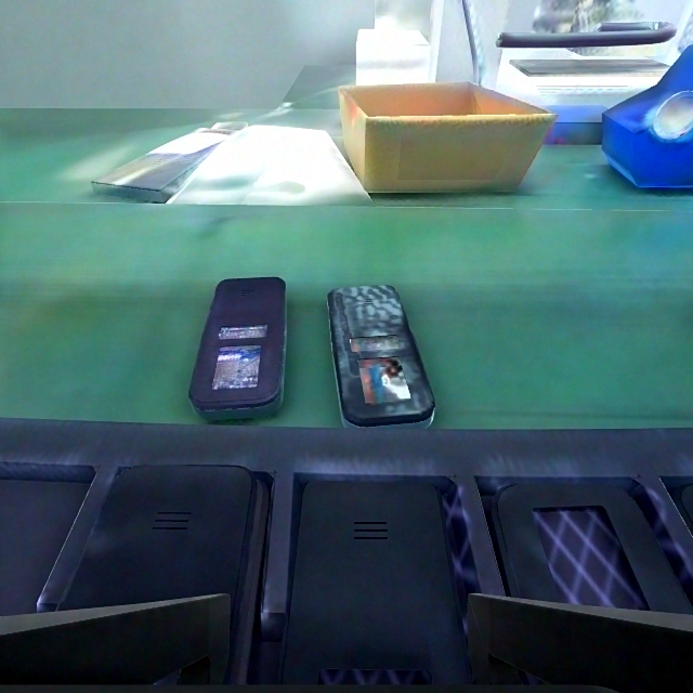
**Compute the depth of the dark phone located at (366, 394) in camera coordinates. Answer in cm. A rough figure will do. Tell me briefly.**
Roughly 22 cm.

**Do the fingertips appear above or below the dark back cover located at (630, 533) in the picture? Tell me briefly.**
The fingertips appear below the dark back cover located at (630, 533) in the picture.

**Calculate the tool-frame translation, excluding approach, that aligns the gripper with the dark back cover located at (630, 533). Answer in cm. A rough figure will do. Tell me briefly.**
Shift 8 cm right and 1 cm up.

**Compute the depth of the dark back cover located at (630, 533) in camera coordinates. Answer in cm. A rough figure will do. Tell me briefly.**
Roughly 13 cm.

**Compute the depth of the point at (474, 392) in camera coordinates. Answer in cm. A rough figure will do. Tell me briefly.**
Roughly 24 cm.

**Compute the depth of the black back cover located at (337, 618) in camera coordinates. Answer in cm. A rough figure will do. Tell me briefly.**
Roughly 12 cm.

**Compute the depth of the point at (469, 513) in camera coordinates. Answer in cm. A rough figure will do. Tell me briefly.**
Roughly 13 cm.

